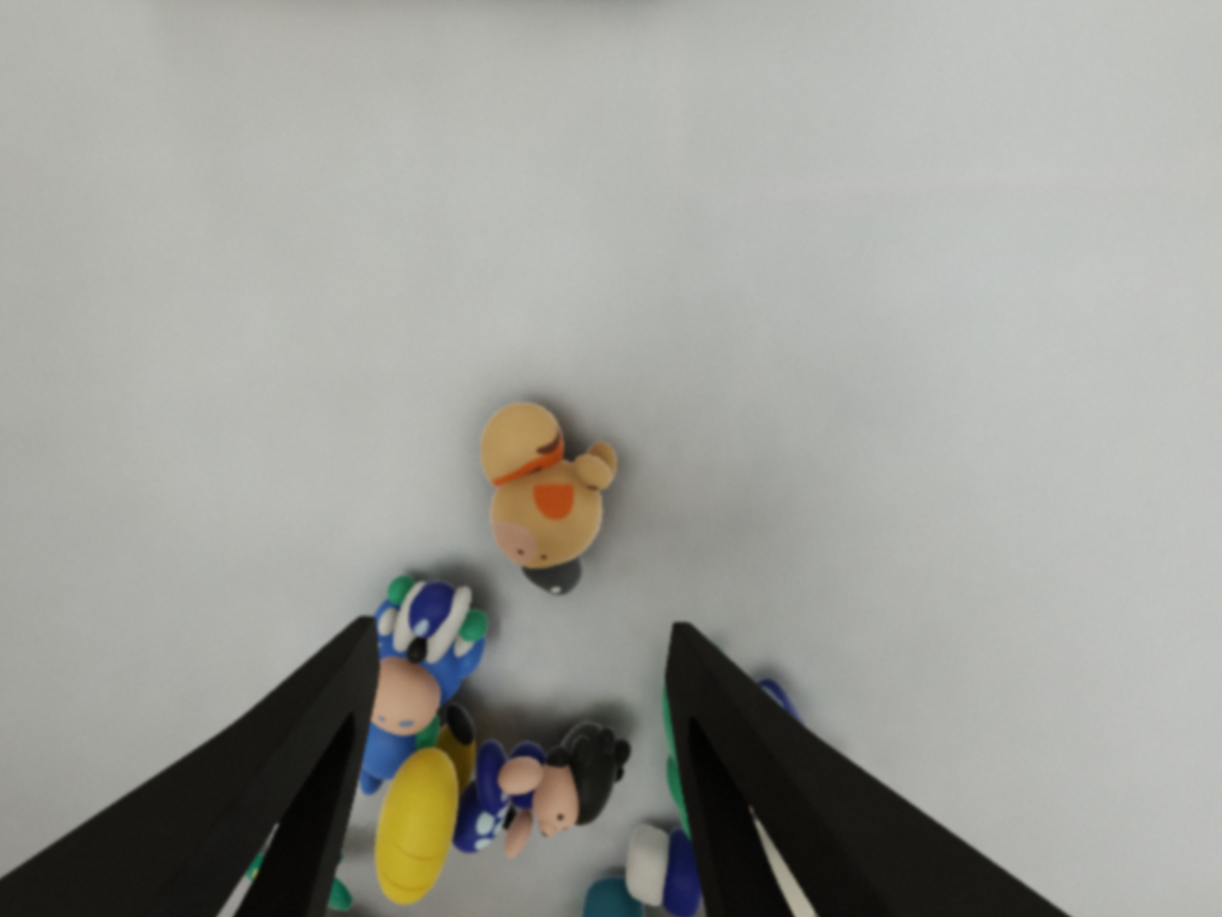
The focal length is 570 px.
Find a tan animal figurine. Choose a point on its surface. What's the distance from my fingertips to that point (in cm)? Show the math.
Where the fingertips would meet: pixel (524, 648), depth ≈ 10.4 cm
Tan animal figurine: pixel (544, 526), depth ≈ 15.3 cm
Ahead = object depth - fingertip depth = 15.3 - 10.4 = 4.9 cm
Right of the fingertips ≈ 0.4 cm
Down from the fingertips ≈ -0.9 cm
Distance = sqrt(ahead^2 + right^2 + down^2) = sqrt(4.9^2 + 0.4^2 + (-0.9)^2) = 5.0 cm
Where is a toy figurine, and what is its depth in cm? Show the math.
Position in the image: (574, 783)
Edges: (378, 827), (601, 726)
Size in pixels = sqrt((601 - 378)^2 + (827 - 726)^2) = 245 px
Actual size ≈ 7.2 cm
Depth = focal length * actual size / size in pixels = 570 * 7.2 / 245 = 16.8 cm
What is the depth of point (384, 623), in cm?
17.5
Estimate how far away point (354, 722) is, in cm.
8.9
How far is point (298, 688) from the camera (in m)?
0.075
